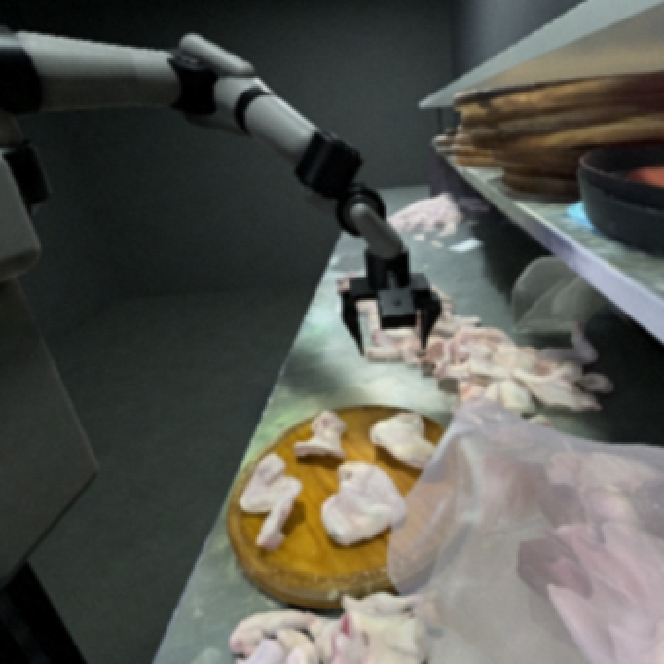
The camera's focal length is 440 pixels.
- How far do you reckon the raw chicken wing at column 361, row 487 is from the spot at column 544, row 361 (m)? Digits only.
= 0.399
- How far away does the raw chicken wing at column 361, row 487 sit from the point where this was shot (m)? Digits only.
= 0.515
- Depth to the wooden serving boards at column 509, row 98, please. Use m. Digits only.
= 0.441
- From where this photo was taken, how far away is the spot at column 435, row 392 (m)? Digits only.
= 0.726
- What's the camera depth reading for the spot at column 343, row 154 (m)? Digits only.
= 0.463
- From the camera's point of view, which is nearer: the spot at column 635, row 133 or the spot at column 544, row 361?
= spot at column 635, row 133
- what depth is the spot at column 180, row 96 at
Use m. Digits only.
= 0.615
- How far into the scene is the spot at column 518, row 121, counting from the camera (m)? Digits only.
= 0.450
